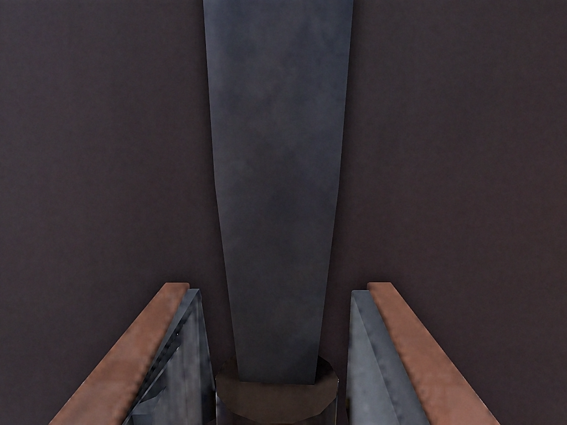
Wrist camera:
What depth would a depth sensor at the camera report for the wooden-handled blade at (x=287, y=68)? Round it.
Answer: 6 cm.
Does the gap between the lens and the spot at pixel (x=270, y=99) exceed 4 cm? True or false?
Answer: True.
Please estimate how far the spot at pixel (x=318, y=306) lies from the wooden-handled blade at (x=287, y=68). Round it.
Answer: 4 cm.
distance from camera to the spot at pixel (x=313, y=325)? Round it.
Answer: 7 cm.
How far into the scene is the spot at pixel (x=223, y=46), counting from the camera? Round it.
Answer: 6 cm.
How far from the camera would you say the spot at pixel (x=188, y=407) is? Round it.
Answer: 6 cm.
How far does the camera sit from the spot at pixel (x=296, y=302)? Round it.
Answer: 6 cm.
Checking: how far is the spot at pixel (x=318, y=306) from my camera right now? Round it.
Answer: 6 cm.
